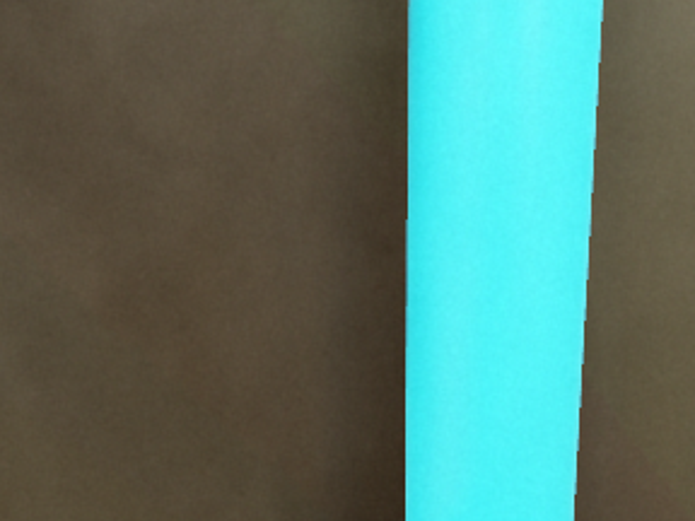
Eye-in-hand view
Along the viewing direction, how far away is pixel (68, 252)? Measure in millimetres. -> It's roughly 130 mm from the lens.
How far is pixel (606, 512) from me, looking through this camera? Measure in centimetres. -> Roughly 14 cm.
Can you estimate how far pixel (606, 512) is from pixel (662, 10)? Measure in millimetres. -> Around 39 mm.
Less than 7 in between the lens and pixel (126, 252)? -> yes
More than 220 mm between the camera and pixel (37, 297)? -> no
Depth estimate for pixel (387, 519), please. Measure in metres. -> 0.14 m or so.
